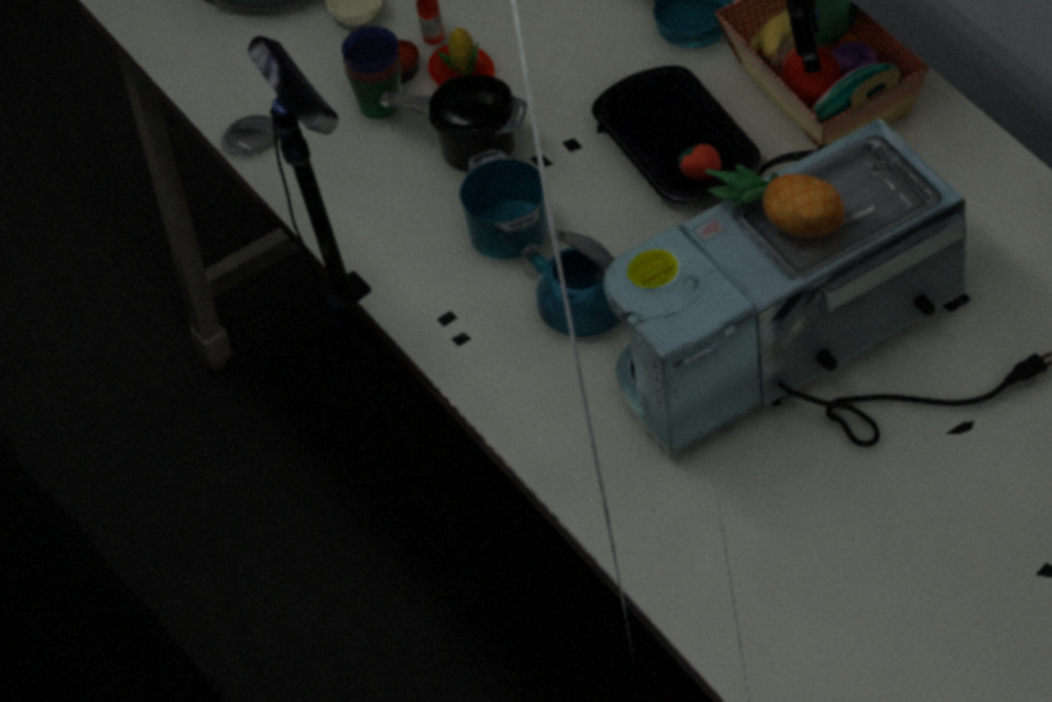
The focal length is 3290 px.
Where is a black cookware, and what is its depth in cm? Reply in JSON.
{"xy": [474, 101], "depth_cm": 443.3}
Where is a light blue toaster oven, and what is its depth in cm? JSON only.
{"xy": [770, 329], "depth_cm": 401.9}
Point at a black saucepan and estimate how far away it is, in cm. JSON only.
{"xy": [487, 140], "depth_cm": 442.1}
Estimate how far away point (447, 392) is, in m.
4.21
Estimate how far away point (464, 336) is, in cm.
427.1
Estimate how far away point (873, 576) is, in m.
3.95
